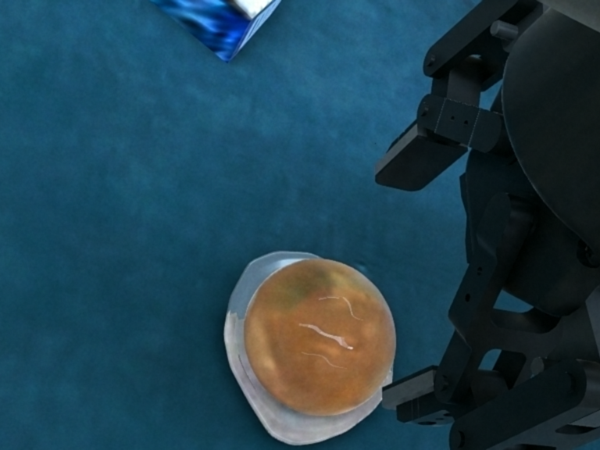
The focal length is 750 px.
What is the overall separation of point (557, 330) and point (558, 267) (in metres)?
0.04

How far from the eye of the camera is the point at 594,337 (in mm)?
186

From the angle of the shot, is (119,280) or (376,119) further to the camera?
(376,119)

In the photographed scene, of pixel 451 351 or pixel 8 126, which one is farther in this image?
pixel 8 126

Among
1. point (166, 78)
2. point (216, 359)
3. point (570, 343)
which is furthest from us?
point (166, 78)

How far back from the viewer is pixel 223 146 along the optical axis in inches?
15.89

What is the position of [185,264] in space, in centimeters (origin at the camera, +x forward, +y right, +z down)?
(36.8, -5.6, 1.9)

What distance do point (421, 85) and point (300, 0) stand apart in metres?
0.09

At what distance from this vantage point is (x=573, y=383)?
17.9 centimetres

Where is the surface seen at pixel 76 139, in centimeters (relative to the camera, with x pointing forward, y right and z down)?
(37.1, -11.0, -4.2)

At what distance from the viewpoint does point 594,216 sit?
0.17 metres

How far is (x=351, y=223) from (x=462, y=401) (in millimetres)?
196

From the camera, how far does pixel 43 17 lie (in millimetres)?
391

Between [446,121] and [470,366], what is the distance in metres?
0.08

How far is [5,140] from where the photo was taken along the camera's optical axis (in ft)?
1.17

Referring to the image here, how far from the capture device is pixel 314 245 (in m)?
0.40

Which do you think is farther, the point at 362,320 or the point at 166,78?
the point at 166,78

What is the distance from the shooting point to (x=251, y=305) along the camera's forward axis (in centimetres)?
35.1

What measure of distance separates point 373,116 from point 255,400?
7.65 inches

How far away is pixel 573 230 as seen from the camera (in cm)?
17.7

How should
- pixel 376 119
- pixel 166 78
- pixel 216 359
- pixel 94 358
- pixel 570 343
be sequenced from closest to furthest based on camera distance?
pixel 570 343 → pixel 94 358 → pixel 216 359 → pixel 166 78 → pixel 376 119

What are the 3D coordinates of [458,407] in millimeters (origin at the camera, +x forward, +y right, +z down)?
(230, 49, 56)

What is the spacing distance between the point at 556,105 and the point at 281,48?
29.9 cm
